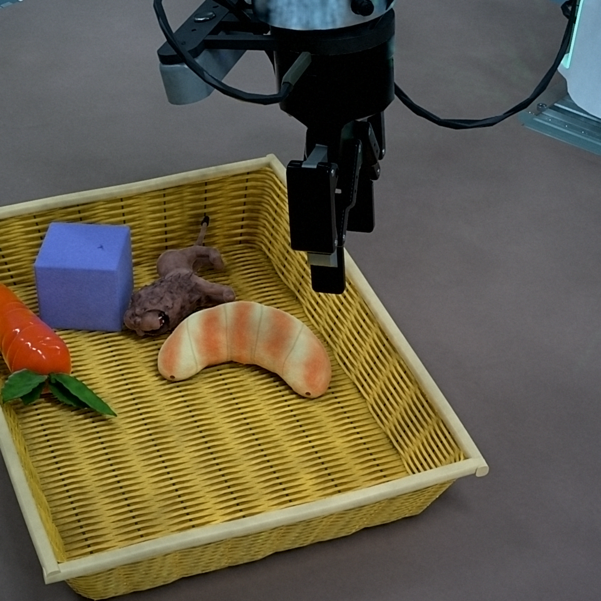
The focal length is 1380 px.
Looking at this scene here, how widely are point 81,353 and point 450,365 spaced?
0.907 ft

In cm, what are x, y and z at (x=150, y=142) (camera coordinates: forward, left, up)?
(130.4, 14.2, 14.9)

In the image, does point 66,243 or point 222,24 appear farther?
point 66,243

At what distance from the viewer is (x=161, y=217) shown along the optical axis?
3.694 ft

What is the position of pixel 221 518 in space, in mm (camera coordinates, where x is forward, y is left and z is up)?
(896, 51, -142)

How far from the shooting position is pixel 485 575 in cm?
86.7

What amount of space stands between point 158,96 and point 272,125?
0.13 meters

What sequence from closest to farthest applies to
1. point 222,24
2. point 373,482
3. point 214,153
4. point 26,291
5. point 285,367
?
point 222,24, point 373,482, point 285,367, point 26,291, point 214,153

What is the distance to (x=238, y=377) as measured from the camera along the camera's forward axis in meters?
1.01

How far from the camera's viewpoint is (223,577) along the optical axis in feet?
2.83

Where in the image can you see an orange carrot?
[50,367]

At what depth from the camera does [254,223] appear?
3.763 feet

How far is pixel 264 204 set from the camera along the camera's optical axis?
1141 millimetres

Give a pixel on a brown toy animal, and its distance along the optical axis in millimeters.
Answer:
[157,307], 1026 millimeters

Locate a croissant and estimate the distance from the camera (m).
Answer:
(206, 342), 1.004 m

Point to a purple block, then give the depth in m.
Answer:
(85, 261), 1.025 m

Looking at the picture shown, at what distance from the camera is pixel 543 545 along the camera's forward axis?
88.9 cm

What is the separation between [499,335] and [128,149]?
0.42 metres

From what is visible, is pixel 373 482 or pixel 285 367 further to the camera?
pixel 285 367

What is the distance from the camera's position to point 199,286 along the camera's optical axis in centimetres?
105.1

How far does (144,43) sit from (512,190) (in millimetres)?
462
